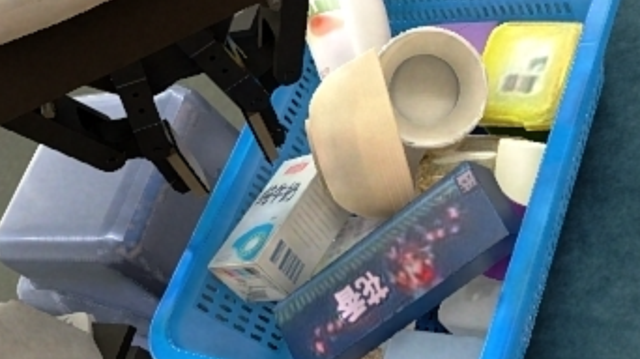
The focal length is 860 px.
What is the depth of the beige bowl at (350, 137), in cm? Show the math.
Actual size: about 10.0 cm
Edges: (335, 69), (376, 218)
Size in the image = sqrt((376 - 335)^2 + (218 - 69)^2) = 155 px
Distance from the camera = focal length * actual size / size in the image = 860 * 10.0 / 155 = 55.5 cm
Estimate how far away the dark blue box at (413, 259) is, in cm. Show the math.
Actual size: about 17.3 cm
Edges: (288, 349), (504, 194)
Size in the image = sqrt((504 - 288)^2 + (349 - 194)^2) = 266 px
Distance from the camera = focal length * actual size / size in the image = 860 * 17.3 / 266 = 55.9 cm
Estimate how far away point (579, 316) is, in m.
0.574
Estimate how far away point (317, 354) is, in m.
0.546
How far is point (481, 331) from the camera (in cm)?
56.8
